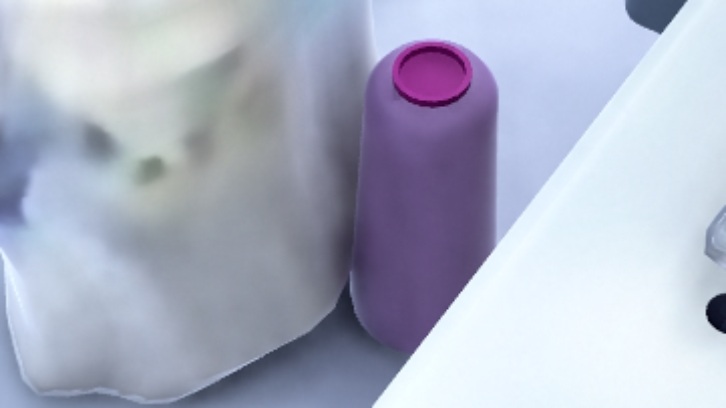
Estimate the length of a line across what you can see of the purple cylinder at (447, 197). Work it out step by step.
True size ≈ 4.9 cm
Edge pixels: (358, 191), (496, 201)
Size in the image = √((496 − 358)² + (201 − 191)²) = 138 px
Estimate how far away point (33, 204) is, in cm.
46.5
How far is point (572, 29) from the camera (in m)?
0.646
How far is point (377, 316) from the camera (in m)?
0.545
